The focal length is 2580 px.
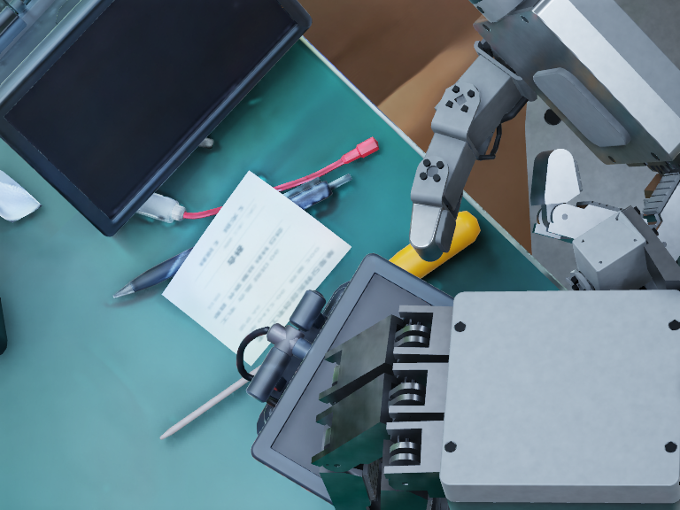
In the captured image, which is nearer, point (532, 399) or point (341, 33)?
point (532, 399)

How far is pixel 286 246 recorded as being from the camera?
55.80 inches

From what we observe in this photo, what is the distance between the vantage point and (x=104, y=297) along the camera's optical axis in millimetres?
1435

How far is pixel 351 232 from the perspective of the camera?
4.659ft

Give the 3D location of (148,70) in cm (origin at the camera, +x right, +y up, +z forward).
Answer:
(-10.1, 9.7, 136.4)

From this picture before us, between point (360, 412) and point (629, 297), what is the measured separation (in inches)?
5.10

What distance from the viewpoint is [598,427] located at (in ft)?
3.600

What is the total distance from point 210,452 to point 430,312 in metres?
0.293

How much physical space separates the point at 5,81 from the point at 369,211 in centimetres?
22.1

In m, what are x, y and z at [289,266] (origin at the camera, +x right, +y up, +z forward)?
(-0.027, -0.006, 1.416)

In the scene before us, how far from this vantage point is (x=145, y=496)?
1.402 metres

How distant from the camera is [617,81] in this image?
4.045 feet

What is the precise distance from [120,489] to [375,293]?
22.2 cm

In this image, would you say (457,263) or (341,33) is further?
(341,33)

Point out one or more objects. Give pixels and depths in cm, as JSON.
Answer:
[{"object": "white paper note", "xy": [261, 277], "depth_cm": 141.7}, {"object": "dark pen", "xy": [148, 278], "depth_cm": 142.3}, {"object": "red wire", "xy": [154, 210], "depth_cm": 143.2}]

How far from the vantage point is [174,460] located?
140.4 cm

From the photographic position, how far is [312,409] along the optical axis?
49.64 inches

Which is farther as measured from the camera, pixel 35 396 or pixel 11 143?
pixel 35 396
